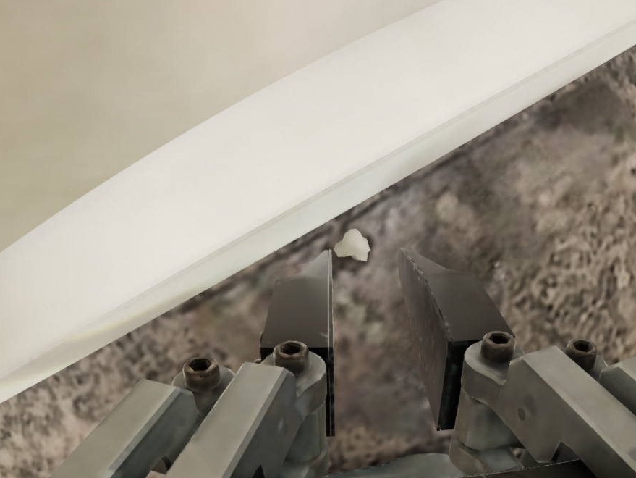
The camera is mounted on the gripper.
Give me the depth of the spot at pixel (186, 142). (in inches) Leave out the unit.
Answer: 4.9
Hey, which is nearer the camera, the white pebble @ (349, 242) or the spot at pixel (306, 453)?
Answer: spot at pixel (306, 453)
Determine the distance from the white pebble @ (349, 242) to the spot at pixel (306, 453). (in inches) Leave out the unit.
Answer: 3.6
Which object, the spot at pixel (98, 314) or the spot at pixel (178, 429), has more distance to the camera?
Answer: spot at pixel (98, 314)
